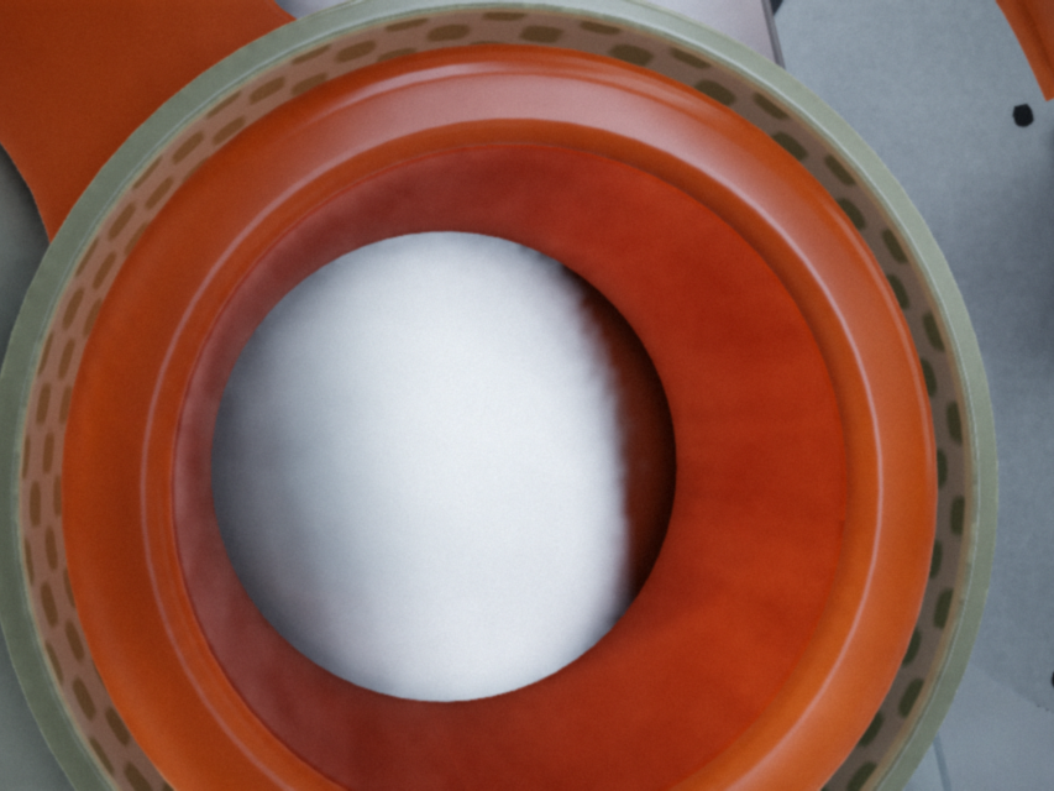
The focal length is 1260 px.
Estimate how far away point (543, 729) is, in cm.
12.8
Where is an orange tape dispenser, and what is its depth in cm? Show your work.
Pixel: (838, 408)
Edge pixels: (68, 417), (931, 417)
Apparent span = 931 - 68 = 863 px
Real span ≈ 6.9 cm
Distance from the camera = focal length · real span / apparent span = 1260 · 6.9 / 863 = 10.1 cm
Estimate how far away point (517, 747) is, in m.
0.124
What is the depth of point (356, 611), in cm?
14.6
